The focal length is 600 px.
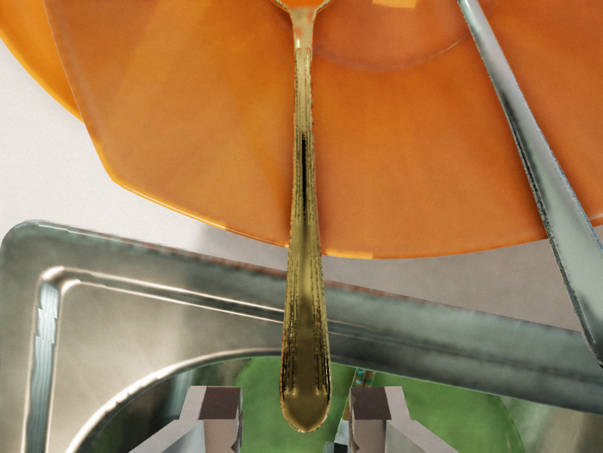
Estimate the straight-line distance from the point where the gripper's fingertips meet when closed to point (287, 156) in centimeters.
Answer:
7.6

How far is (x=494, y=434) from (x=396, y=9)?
350mm

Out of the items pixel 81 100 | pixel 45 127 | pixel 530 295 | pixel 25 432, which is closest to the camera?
pixel 81 100

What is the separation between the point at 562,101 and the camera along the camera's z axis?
18.6cm

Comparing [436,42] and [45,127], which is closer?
[436,42]

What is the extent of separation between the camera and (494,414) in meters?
0.440

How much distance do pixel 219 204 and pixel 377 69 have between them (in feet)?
0.259

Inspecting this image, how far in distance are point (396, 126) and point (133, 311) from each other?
0.463ft

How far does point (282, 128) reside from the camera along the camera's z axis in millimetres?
195

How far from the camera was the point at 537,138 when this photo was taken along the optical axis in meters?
0.170

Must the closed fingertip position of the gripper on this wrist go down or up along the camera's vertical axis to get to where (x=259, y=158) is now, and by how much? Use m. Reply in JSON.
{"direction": "up", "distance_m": 0.073}

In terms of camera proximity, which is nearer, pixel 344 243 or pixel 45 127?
pixel 344 243

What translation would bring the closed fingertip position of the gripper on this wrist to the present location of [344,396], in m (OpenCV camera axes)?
(0.033, 0.074, 0.268)

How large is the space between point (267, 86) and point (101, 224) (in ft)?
0.316

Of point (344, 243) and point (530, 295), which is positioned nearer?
point (344, 243)

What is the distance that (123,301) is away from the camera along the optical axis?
0.856 feet

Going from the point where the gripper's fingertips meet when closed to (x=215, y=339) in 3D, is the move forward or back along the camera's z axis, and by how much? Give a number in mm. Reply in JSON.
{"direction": "forward", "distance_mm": 93}

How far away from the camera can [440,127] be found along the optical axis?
19.9cm

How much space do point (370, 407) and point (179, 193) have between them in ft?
0.263

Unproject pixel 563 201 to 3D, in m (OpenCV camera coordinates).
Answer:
(0.074, -0.007, 0.170)

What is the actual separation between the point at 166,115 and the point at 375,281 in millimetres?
118

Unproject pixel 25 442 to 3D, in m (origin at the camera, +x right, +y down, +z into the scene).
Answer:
(-0.128, 0.100, 0.277)

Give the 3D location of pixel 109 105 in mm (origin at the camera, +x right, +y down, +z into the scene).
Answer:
(-54, -34, 169)

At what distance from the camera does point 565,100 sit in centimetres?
18.6

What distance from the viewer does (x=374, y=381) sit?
1.434ft

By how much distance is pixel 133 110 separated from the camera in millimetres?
173

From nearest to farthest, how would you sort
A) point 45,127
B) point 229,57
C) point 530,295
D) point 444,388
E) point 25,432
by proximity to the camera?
point 229,57 → point 45,127 → point 530,295 → point 25,432 → point 444,388
